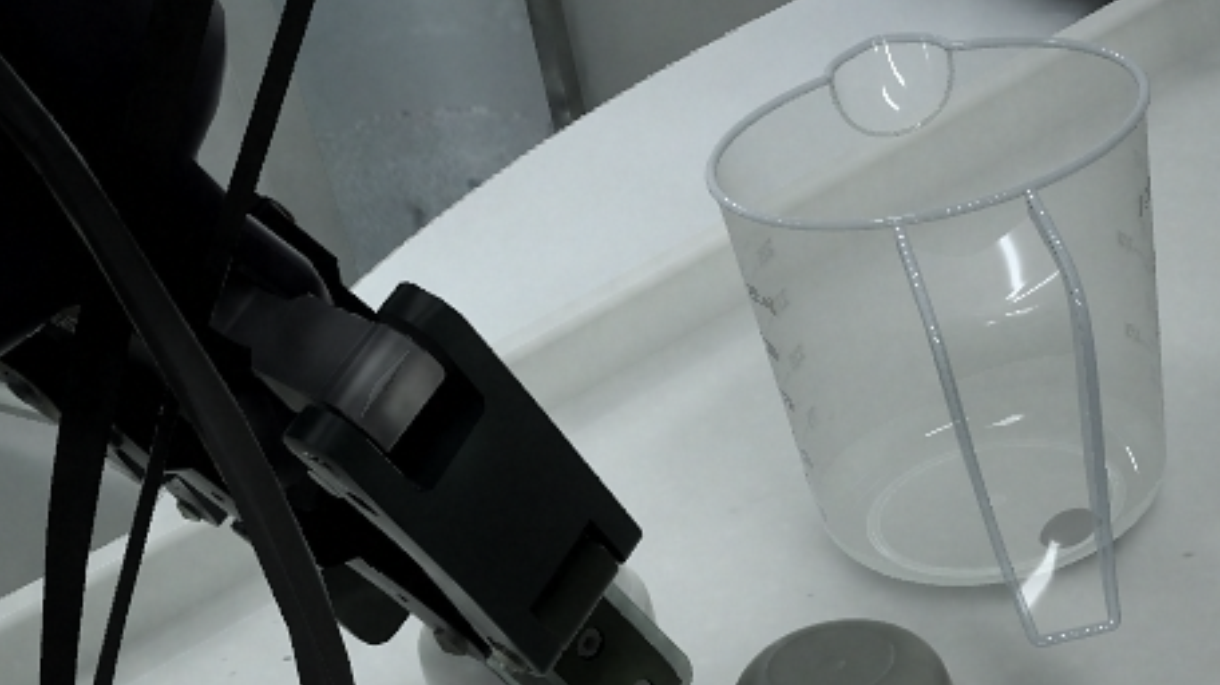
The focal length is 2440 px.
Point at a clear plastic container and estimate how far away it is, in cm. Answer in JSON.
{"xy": [959, 317], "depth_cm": 40.4}
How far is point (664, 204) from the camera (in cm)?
68.7
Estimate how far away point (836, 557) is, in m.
0.492
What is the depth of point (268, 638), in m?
0.525
